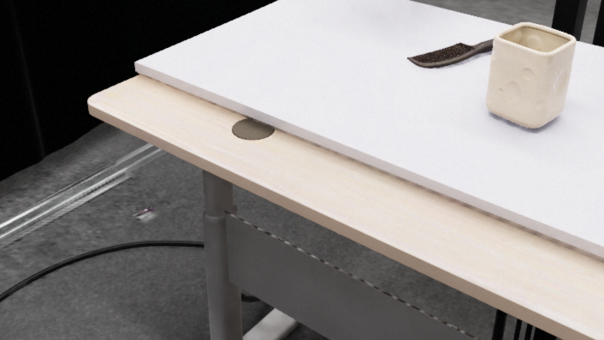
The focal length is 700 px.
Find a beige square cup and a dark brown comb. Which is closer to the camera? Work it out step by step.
Beige square cup: at (524, 83), depth ≈ 86.5 cm
Dark brown comb: at (446, 58), depth ≈ 107.2 cm
Compare the depths: 86.5 < 107.2
Closer: beige square cup
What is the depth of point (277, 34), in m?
1.166
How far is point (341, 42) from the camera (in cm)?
114.1
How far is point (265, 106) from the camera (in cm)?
94.1
